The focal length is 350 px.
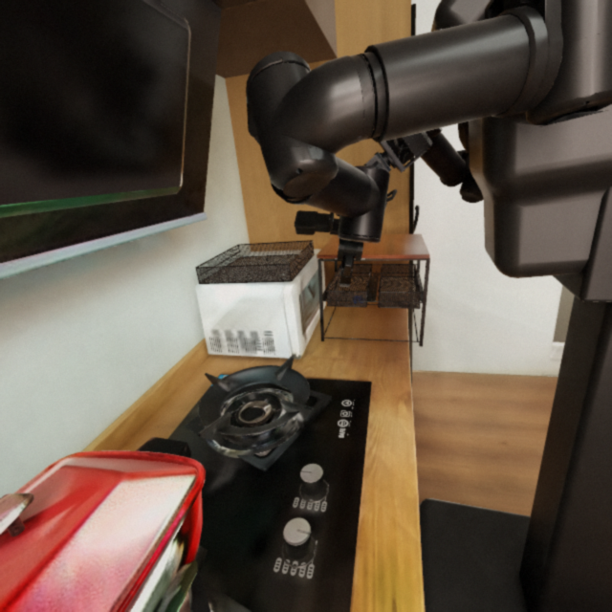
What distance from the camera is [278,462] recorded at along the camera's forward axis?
2.070 feet

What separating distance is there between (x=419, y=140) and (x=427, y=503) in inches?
47.17

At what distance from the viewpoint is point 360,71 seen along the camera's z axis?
0.311 meters

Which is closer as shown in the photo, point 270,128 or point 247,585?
point 270,128

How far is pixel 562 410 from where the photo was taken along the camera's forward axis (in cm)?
74.2

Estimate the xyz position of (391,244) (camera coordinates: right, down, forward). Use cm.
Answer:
(25.6, -18.4, 103.8)

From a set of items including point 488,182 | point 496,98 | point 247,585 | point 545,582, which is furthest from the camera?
point 545,582

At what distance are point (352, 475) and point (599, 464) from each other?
0.498 meters

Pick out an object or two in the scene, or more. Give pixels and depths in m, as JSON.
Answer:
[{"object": "black mesh tray", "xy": [243, 270], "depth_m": 0.928}, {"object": "black metal rack", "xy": [423, 300], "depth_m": 0.943}, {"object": "red pot lid", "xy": [123, 518], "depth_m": 0.337}, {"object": "black mesh drawer", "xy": [405, 289], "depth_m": 1.106}, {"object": "stove fixture", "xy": [279, 373], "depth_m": 0.807}, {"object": "white appliance", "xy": [235, 325], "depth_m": 0.974}]

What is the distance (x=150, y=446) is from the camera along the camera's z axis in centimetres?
49.7

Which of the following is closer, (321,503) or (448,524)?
(321,503)

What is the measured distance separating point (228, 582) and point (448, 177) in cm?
105.2

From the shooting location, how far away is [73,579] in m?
0.288

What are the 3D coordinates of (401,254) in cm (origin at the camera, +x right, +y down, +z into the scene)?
(25.0, -13.4, 91.3)

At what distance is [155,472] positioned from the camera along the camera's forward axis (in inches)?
15.15

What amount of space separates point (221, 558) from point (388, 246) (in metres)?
0.832

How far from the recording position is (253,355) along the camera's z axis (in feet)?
3.269

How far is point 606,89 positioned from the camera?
33.4 cm
